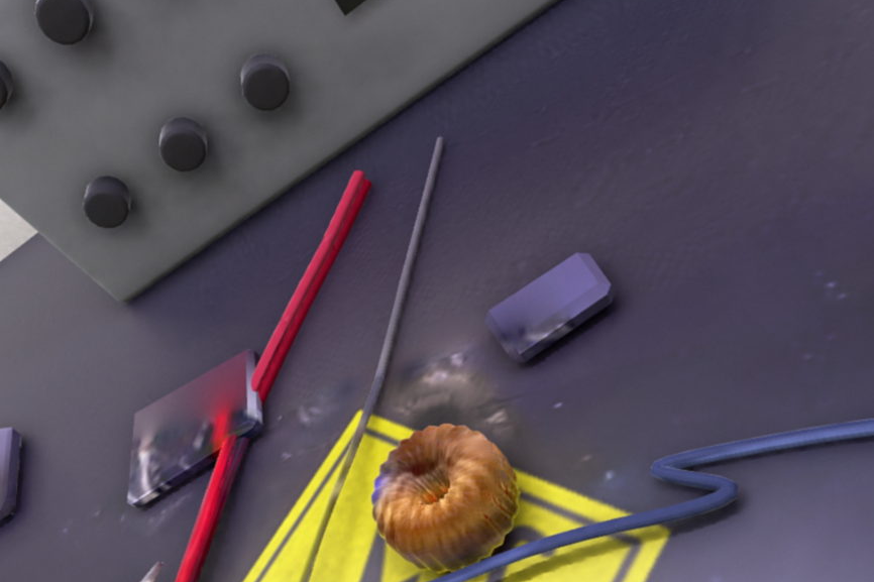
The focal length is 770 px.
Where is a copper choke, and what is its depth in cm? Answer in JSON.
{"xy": [443, 508], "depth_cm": 16.0}
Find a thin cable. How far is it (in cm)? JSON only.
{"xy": [322, 527], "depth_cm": 18.9}
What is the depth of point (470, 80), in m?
0.30
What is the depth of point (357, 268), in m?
0.26
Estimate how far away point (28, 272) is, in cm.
46.6
